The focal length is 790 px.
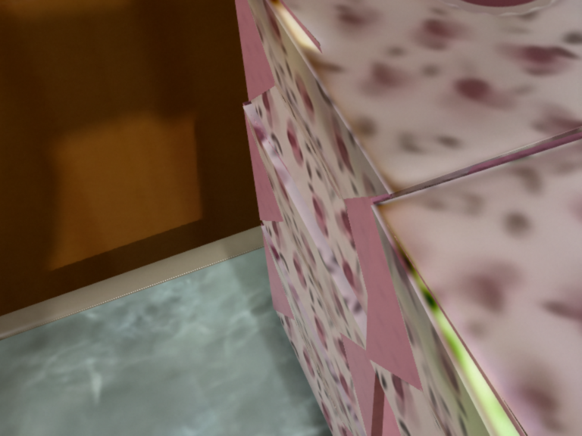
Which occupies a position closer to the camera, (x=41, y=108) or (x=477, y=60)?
(x=477, y=60)

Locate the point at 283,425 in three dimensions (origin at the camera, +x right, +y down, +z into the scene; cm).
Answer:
(-0.3, 9.7, 36.8)

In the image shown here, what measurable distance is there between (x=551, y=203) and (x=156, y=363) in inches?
10.34

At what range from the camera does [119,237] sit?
48.3 cm

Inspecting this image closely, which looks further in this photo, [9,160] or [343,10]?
[9,160]

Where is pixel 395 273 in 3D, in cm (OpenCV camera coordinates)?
(2.3, 1.2, 17.3)

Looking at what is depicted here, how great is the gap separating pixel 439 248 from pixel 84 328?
0.920 ft

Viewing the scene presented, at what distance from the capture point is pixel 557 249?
165 mm

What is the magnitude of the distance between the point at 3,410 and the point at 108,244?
13.2 cm

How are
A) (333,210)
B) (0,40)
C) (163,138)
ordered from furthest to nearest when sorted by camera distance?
(163,138), (0,40), (333,210)

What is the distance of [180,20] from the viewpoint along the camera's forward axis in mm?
383

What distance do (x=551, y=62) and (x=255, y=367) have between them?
23.5cm

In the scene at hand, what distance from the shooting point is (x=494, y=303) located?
0.516 ft

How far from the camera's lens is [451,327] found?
0.507 feet

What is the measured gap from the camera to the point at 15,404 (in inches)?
15.02

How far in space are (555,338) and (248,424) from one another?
24.1cm

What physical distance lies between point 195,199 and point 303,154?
243mm

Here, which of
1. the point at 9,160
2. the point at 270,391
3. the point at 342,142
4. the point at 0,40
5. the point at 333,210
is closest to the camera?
the point at 342,142

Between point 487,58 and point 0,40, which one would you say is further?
point 0,40

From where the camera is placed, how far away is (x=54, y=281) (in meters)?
0.490

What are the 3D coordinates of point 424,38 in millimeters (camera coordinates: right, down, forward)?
(35, -47, 208)

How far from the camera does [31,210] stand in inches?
17.22

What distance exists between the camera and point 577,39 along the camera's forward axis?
204 millimetres
